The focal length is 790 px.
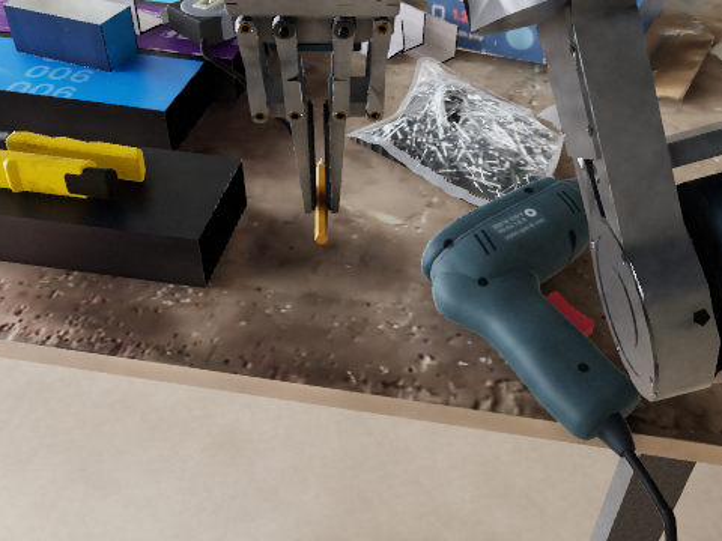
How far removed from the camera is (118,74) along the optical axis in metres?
0.675

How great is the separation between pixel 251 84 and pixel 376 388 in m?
0.189

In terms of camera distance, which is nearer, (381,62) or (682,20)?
(381,62)

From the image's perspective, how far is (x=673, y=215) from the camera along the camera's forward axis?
235 millimetres

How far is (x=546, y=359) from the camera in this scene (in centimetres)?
45.0

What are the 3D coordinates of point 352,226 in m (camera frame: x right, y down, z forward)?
(-0.006, -0.033, 0.591)

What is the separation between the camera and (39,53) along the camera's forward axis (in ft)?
2.278

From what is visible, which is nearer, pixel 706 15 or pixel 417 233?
pixel 417 233

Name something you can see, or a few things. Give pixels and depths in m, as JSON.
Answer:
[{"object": "blue gray electric drill", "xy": [497, 257], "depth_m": 0.496}, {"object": "long black profile", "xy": [124, 233], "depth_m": 0.519}]

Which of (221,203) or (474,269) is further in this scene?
(221,203)

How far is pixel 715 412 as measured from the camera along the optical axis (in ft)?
1.507

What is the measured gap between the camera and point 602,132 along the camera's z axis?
23.2 cm

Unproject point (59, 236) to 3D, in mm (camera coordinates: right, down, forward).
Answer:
(-198, -22, 532)

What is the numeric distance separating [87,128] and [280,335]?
0.911ft

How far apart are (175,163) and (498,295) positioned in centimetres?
25.4

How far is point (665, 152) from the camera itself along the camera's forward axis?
23.2cm

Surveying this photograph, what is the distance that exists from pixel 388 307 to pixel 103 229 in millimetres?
192

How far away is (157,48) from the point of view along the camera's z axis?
0.711m
